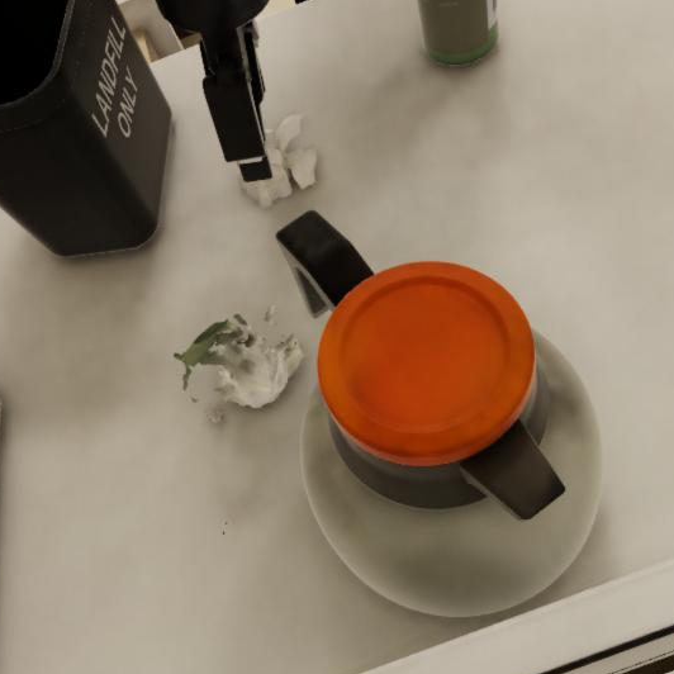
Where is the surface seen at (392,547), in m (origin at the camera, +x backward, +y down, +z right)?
(-0.329, 0.098, 0.026)

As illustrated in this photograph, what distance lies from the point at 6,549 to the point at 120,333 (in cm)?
17.5

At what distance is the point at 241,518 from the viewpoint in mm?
469

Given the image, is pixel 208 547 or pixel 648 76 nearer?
pixel 208 547

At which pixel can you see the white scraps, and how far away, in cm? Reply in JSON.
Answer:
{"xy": [279, 181], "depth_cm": 59.7}

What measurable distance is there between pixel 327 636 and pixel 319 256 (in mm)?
230

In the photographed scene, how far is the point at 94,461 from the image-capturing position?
51.8 centimetres

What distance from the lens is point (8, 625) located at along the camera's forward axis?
471 millimetres

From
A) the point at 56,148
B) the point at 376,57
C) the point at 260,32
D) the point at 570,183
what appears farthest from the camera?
the point at 260,32

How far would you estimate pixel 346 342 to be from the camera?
0.30 metres

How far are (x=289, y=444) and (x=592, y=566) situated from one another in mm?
208

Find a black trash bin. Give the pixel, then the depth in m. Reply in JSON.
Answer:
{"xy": [69, 160], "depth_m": 0.513}

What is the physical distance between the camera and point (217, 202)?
2.017 feet

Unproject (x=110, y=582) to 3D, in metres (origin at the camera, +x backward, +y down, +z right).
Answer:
(-0.469, 0.161, -0.148)

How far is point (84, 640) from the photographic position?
45.4 centimetres

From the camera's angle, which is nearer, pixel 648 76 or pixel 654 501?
pixel 654 501

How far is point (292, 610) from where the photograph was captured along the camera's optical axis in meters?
0.43

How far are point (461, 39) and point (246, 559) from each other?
1.454ft

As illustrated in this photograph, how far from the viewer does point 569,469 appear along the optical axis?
0.33 meters
